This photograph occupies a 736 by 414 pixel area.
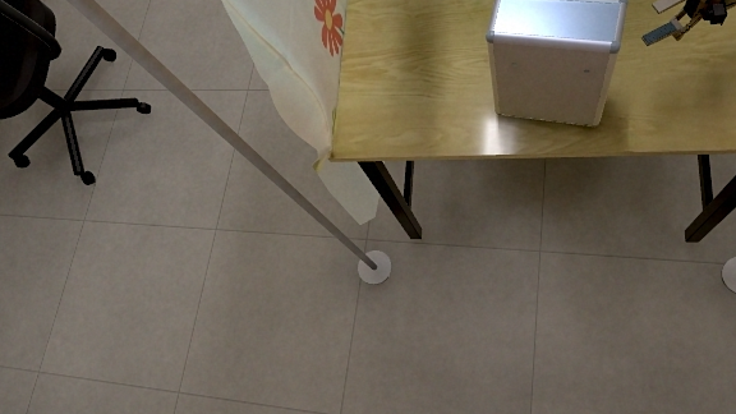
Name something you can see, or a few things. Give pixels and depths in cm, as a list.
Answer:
- rectangular box (573, 55): 89.3 cm

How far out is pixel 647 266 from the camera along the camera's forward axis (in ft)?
5.525

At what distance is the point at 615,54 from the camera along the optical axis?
2.825ft

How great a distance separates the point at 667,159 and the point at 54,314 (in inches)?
91.24

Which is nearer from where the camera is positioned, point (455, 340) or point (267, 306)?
point (455, 340)

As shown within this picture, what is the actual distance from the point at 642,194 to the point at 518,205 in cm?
39.9

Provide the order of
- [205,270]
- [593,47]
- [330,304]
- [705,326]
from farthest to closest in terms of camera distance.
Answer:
[205,270], [330,304], [705,326], [593,47]

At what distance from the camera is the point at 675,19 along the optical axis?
945 millimetres

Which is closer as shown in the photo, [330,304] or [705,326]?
[705,326]

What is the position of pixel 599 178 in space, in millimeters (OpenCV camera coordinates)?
(780, -96, 1817)

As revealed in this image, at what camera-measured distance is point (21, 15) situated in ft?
6.147

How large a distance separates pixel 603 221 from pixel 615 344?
1.298ft

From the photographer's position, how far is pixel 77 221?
91.80 inches

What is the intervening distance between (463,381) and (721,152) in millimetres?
1025

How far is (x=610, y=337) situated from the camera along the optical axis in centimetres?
164.4

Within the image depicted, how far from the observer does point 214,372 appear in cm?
195.4

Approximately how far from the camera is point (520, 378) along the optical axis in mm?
1675

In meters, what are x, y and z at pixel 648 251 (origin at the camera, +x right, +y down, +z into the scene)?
(0.891, 0.140, 1.698)
